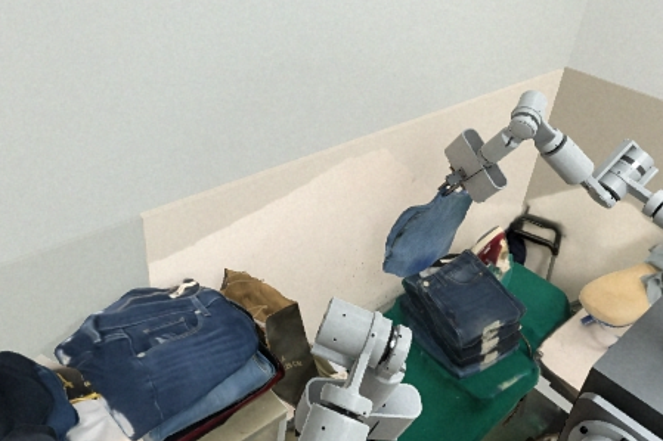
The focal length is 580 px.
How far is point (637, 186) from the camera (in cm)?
127.2
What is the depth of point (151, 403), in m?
0.917
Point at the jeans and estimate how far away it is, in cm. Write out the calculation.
Location: (136, 362)
Opposite edges: (96, 394), (224, 296)
Apparent size = sqrt((224 - 96)^2 + (394 - 296)^2) = 161 px
Actual size: about 27.5 cm
Depth = focal length * actual size / apparent size = 580 * 27.5 / 161 = 99.1 cm
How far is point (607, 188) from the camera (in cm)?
130.8
